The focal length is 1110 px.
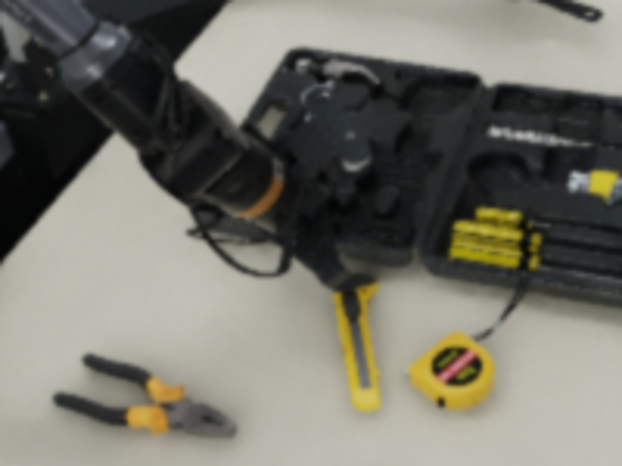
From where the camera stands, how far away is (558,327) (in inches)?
36.39

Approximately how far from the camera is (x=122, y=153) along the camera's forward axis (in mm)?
1145

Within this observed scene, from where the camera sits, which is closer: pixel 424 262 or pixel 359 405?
pixel 359 405

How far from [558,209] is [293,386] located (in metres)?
0.287

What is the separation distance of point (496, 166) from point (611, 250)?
0.531ft

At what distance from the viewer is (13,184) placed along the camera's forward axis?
1.353 meters

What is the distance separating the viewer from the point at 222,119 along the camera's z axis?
0.771m

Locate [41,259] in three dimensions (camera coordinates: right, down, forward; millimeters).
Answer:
(-246, 24, 1045)

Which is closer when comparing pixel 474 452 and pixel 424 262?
pixel 474 452

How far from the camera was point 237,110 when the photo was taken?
118.0cm

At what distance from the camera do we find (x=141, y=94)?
0.745 metres

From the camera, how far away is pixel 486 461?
0.839 m

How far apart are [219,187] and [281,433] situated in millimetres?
207

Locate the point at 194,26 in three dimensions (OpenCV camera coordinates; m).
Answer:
(-0.146, -0.261, 1.411)

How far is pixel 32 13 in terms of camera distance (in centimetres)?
72.2

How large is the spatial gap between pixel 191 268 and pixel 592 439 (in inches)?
15.25
